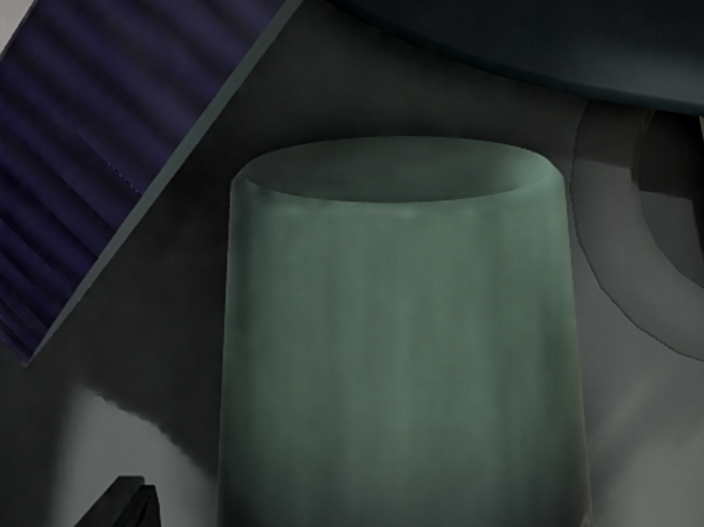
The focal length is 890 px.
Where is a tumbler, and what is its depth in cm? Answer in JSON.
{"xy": [352, 267], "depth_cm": 12.3}
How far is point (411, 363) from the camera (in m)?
0.126
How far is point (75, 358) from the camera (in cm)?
20.0
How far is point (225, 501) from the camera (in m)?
0.149
